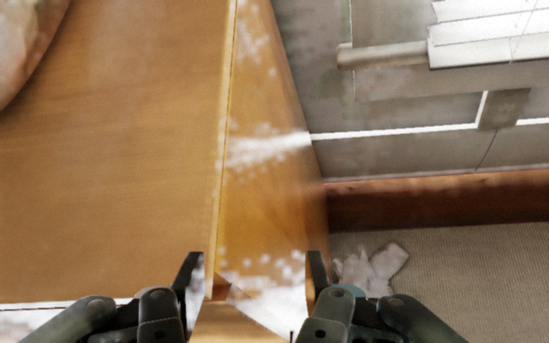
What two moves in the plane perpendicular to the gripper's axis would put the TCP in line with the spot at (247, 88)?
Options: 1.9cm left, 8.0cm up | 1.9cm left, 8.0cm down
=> 1.9cm left, 8.0cm up
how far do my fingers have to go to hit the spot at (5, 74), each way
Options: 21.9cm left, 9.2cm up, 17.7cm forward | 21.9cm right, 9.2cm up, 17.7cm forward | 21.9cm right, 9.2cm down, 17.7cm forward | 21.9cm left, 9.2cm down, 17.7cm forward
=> 21.9cm left, 9.2cm up, 17.7cm forward
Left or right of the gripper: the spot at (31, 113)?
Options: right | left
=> left
